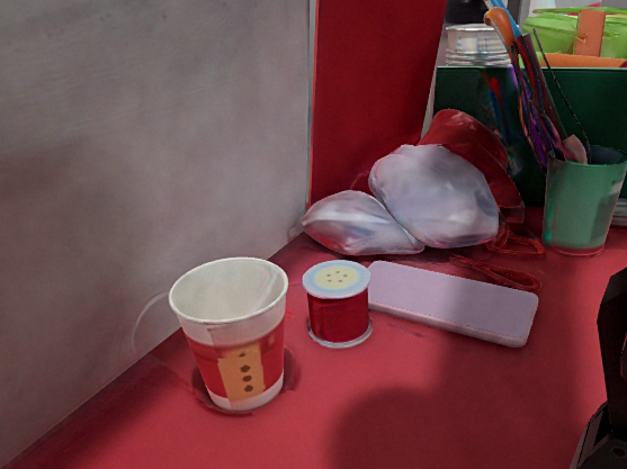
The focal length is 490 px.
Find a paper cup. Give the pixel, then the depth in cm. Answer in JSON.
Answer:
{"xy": [232, 342], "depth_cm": 27.7}

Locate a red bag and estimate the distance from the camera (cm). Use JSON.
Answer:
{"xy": [483, 150], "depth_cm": 46.5}

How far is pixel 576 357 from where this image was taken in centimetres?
33.3

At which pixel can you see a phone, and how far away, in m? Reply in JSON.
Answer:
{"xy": [492, 323], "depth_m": 0.359}

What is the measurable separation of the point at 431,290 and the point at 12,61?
316 millimetres

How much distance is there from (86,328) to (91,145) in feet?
0.382

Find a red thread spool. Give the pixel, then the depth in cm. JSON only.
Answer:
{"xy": [345, 290], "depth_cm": 34.5}

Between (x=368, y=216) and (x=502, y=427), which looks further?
(x=368, y=216)

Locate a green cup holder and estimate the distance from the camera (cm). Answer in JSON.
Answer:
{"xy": [590, 218], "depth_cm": 43.3}

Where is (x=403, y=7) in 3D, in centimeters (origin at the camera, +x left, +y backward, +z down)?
(-8.4, -46.1, -20.8)

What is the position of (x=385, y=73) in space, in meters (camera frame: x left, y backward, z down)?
(-0.072, -0.492, -0.158)

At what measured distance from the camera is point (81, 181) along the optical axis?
29.1cm

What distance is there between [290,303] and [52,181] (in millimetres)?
209

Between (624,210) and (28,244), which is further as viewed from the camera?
(624,210)

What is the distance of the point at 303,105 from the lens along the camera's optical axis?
46.2cm

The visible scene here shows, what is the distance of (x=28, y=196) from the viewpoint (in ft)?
0.874

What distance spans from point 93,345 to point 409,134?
38.9 centimetres

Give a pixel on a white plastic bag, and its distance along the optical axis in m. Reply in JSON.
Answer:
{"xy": [405, 215], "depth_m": 0.451}

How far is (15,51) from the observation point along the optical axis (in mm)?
244

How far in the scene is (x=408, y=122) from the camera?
54.5 centimetres

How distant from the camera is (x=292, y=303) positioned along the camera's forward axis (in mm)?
421

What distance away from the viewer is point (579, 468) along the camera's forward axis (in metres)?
0.147

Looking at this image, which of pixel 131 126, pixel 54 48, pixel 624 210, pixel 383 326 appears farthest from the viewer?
pixel 624 210
